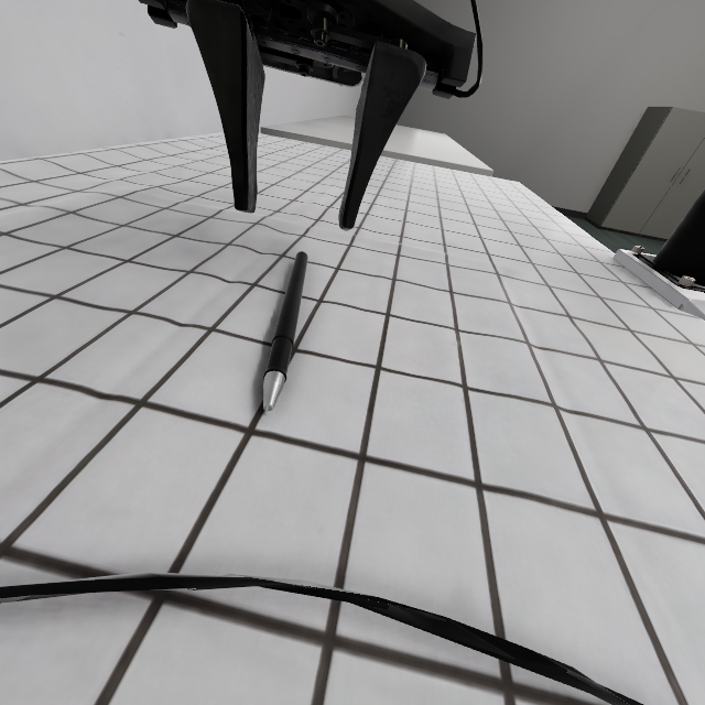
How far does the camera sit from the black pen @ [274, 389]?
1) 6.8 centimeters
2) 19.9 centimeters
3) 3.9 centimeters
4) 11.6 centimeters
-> 4) 11.6 centimeters
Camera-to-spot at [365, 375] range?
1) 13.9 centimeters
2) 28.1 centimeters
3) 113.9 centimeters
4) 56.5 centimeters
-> 1) 13.9 centimeters
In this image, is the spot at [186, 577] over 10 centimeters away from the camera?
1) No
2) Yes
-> 1) No
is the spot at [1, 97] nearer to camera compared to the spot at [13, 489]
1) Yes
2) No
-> 2) No
